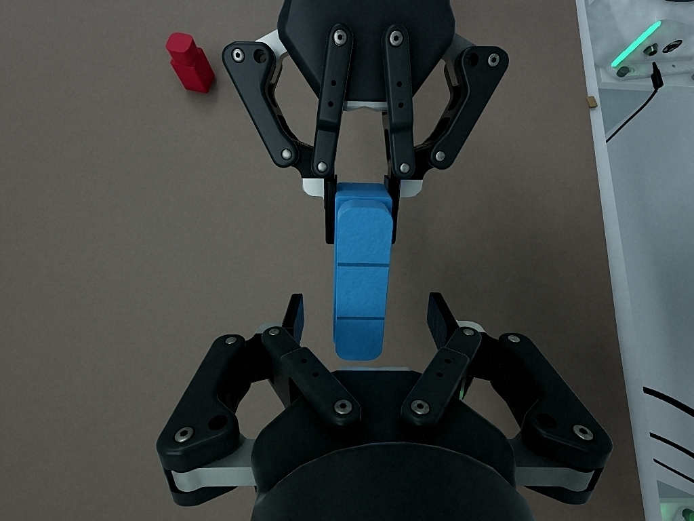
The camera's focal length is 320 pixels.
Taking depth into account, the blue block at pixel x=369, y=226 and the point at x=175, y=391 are 27.8cm apart.
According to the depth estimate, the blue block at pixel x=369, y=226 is 15.4cm from the camera.
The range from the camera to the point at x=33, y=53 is 41.8cm.
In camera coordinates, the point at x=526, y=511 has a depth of 7.2cm.
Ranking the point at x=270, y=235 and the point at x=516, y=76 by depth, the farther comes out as the point at x=516, y=76.
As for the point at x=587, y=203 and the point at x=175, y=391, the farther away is the point at x=587, y=203.
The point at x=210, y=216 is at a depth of 36.2cm.
